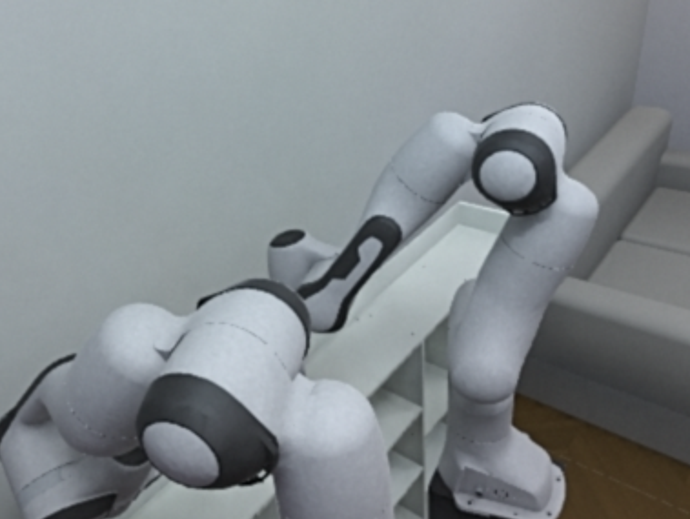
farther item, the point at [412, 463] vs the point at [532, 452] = point at [412, 463]
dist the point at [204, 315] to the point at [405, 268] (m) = 1.31
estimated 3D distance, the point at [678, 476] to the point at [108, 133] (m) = 2.42
